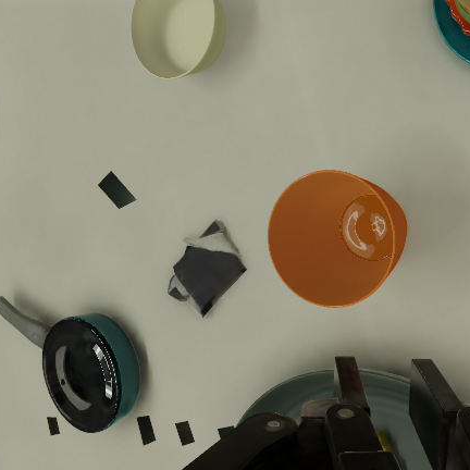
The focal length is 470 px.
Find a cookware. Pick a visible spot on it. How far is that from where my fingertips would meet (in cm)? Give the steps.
Where the fingertips would meet: pixel (380, 385), depth ≈ 16.5 cm
Cookware: pixel (78, 347), depth ≈ 44.0 cm
Ahead = object depth - fingertip depth = 44.0 - 16.5 = 27.5 cm
Right of the fingertips ≈ -23.7 cm
Down from the fingertips ≈ 5.3 cm
Straight-line distance = sqrt(ahead^2 + right^2 + down^2) = sqrt(27.5^2 + (-23.7)^2 + 5.3^2) = 36.7 cm
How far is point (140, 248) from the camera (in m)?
0.438
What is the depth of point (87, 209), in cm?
46.6
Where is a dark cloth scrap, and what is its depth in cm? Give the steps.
Pixel: (193, 273)
Edge pixels: (185, 250), (227, 289)
Apparent span = sqrt((227 - 185)^2 + (289 - 250)^2) = 57 px
Physical span ≈ 5.2 cm
Depth = focal length * physical span / apparent span = 470 * 5.2 / 57 = 42.9 cm
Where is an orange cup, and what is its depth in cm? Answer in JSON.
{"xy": [354, 242], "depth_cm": 33.8}
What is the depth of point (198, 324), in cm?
41.6
